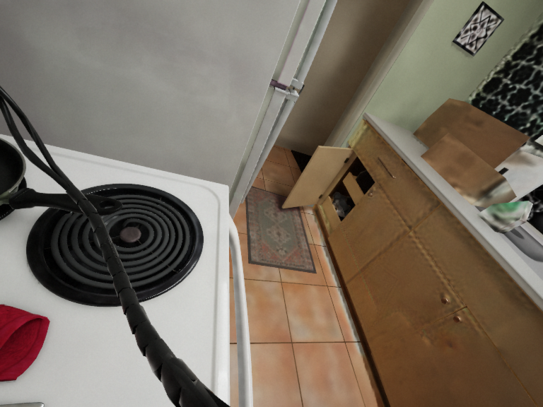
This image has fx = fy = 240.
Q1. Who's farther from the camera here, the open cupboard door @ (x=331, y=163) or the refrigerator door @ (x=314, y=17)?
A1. The open cupboard door.

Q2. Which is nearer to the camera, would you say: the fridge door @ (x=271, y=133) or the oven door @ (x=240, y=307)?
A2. The oven door.

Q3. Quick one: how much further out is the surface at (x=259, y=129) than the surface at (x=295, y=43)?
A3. 5.7 inches.

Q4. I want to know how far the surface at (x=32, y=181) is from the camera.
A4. 16.1 inches.

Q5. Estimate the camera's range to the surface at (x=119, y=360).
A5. 11.5 inches.

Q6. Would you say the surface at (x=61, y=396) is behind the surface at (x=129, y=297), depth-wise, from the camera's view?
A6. Yes.

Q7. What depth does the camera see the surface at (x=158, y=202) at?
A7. 18.6 inches.

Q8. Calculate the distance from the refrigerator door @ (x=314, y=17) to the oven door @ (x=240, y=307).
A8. 25.7 inches.

